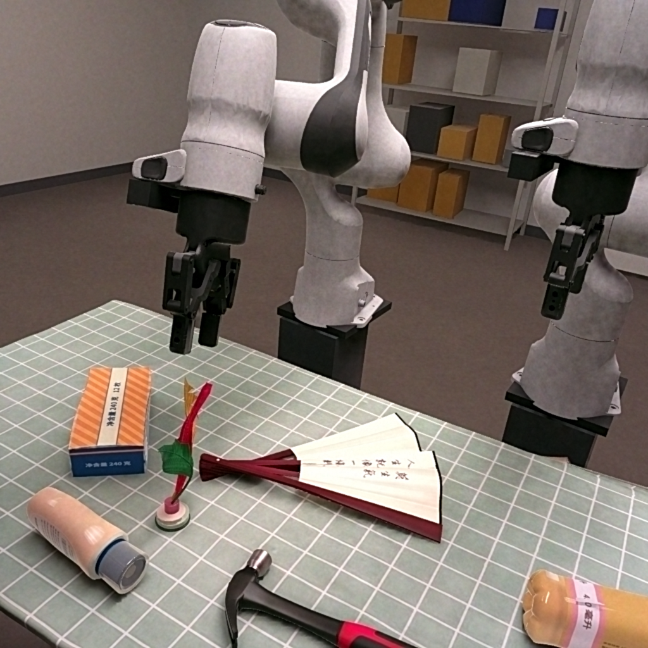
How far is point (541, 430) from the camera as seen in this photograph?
3.414ft

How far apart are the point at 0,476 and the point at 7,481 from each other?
15 millimetres

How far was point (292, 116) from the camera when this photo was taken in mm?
665

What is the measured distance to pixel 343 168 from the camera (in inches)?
27.33

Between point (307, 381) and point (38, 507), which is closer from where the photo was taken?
point (38, 507)

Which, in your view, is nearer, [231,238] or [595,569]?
[231,238]

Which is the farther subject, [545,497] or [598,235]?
[545,497]

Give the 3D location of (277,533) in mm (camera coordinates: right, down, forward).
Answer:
(-57, 255, 742)

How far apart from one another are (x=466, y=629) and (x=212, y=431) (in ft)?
1.462

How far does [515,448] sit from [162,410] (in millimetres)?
549

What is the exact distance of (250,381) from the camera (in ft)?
3.432

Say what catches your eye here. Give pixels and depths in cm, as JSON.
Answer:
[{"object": "colourful feather shuttlecock", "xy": [180, 518], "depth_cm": 72.8}, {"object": "squeeze bottle", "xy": [54, 513], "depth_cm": 65.3}, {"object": "folding fan", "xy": [383, 479], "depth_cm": 81.6}]

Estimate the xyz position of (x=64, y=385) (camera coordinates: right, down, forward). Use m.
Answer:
(-0.420, 0.100, 0.984)

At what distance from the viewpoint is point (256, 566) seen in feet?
2.196

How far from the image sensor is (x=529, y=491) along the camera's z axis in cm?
85.1

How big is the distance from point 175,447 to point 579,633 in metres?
0.461

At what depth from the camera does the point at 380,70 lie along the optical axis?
1.058 metres

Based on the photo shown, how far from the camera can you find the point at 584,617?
23.82 inches
